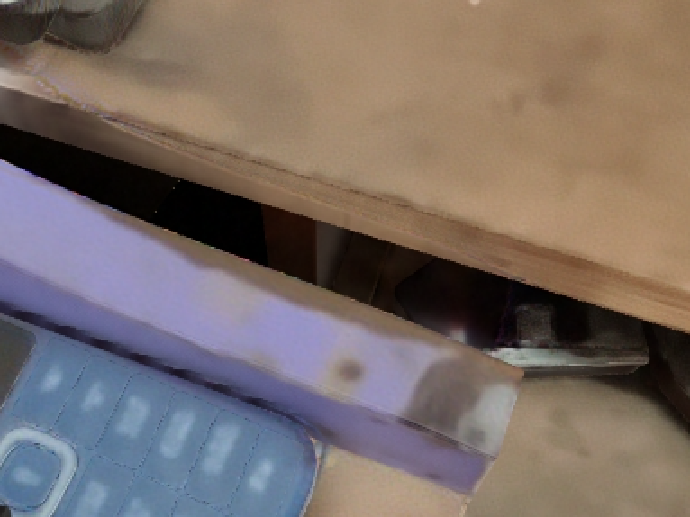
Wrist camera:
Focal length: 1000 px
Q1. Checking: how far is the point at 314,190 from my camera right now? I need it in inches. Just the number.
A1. 8.1

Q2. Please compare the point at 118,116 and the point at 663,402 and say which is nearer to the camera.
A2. point at 118,116

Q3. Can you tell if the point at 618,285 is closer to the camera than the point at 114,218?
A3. nope

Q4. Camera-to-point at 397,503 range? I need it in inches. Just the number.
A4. 7.0

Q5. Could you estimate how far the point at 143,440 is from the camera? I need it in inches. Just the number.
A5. 6.5

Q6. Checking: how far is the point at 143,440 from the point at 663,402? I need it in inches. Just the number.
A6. 6.2

